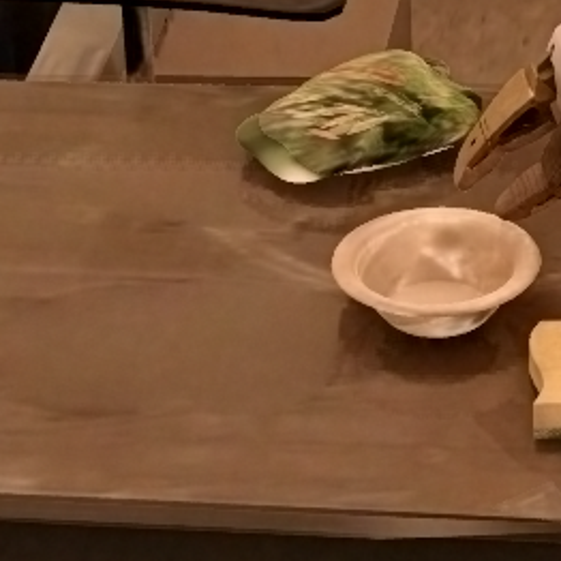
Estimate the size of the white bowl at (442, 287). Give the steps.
Physical span ≈ 14.7 cm
Edges: (331, 273), (536, 273)
Span in the image = 536 - 331 = 205 px
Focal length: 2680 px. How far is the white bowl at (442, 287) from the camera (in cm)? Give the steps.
Depth = focal length · physical span / span in the image = 2680 · 14.7 / 205 = 192.2 cm
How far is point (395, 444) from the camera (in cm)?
183.6
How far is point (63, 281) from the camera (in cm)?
203.1
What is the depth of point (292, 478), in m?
1.809
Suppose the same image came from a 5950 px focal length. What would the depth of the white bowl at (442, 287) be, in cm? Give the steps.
Depth = focal length · physical span / span in the image = 5950 · 14.7 / 205 = 426.7 cm
